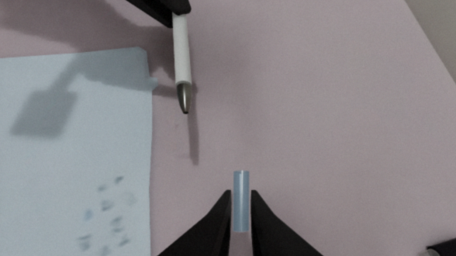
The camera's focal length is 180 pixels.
How much approach distance remains between the fingertips and the pen barrel near (179, 53) (metres)?
Answer: approximately 0.029m
Which way is the pen barrel near (179, 53) from the gripper, left or right?
Answer: left
